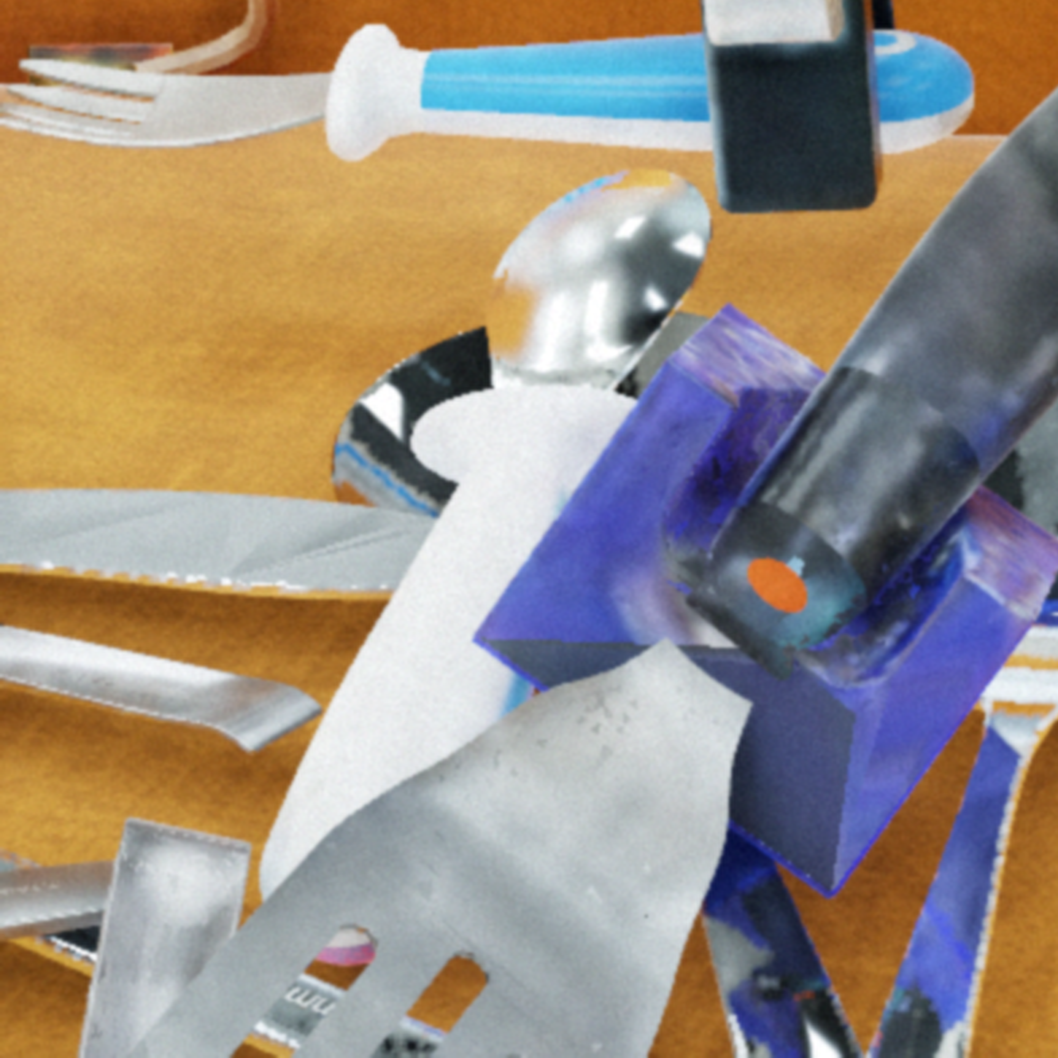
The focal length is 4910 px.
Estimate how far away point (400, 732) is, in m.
0.547
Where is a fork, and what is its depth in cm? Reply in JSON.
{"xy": [584, 79], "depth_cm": 66.3}
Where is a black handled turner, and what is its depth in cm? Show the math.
Pixel: (792, 619)
Edge pixels: (559, 514), (912, 788)
Size in the image = √((912 - 559)² + (788 - 514)²) = 447 px
True size ≈ 4.7 cm
Depth = focal length × true size / size in the image = 4910 × 4.7 / 447 = 51.6 cm
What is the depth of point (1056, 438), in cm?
62.3
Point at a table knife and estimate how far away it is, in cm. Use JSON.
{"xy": [55, 535], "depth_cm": 61.7}
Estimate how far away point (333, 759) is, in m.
0.546
